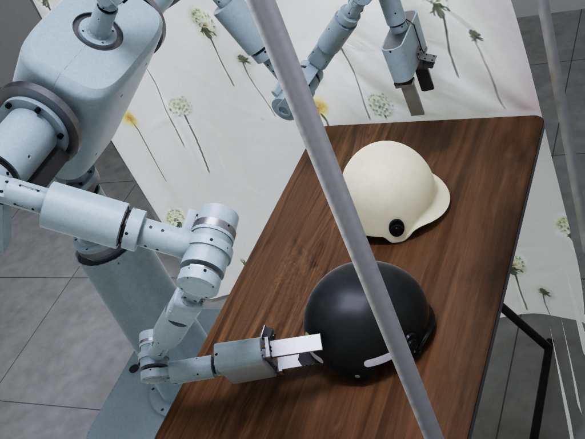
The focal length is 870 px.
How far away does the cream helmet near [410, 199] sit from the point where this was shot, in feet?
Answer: 5.9ft
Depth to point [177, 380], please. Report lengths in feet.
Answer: 5.2ft
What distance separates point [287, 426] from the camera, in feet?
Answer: 5.1ft
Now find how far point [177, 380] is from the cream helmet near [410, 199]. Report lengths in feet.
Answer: 2.0ft
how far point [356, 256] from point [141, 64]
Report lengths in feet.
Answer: 2.6ft
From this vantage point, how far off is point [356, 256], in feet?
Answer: 3.1ft
